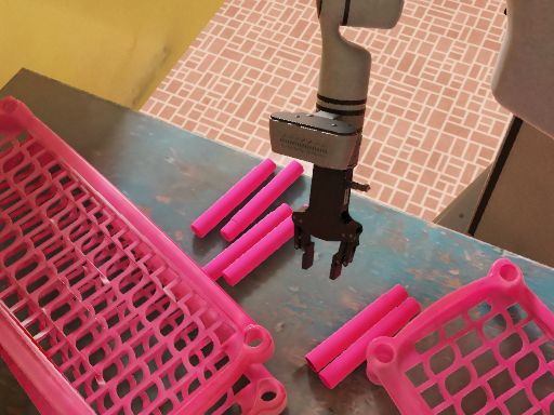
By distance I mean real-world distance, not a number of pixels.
Point (118, 228) and point (95, 230) are 4.7 cm apart.
Measured in 3D, the distance from the pink tube leg at pixel (213, 211) to the pink grid shelf at pixel (44, 366) is 32.2 cm.
Comparing how far the pink grid shelf at pixel (44, 366) and the pink tube leg at pixel (213, 211) are from the camera, the farther is the pink tube leg.
Point (118, 228) appears at a camera distance of 96.6 cm.
From where the picture was taken, point (537, 2) is about 67.2 cm away.
Point (295, 227) sits 80.8 cm from the camera.
Along the camera's viewing axis, point (95, 230) is 92.5 cm out.
